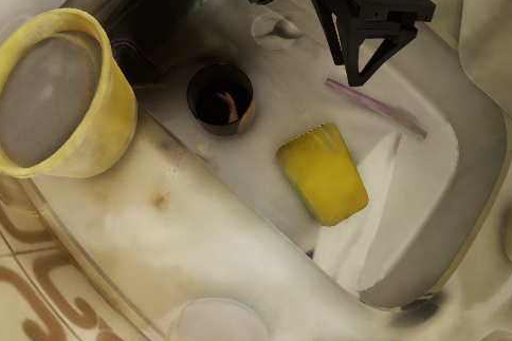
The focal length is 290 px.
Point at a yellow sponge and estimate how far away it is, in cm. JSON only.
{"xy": [341, 184], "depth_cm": 31.0}
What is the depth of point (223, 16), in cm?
38.4
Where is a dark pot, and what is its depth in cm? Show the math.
Pixel: (213, 92)
Edges: (205, 66), (238, 132)
Apparent span = √((238 - 205)² + (132 - 66)²) = 74 px
Actual span ≈ 8.6 cm
Depth = focal length × actual span / apparent span = 290 × 8.6 / 74 = 33.7 cm
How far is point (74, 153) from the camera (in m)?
0.160
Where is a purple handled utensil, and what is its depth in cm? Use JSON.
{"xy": [383, 108], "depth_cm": 33.0}
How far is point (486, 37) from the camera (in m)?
0.154
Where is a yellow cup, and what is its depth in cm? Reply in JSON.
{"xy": [56, 69], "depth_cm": 17.3}
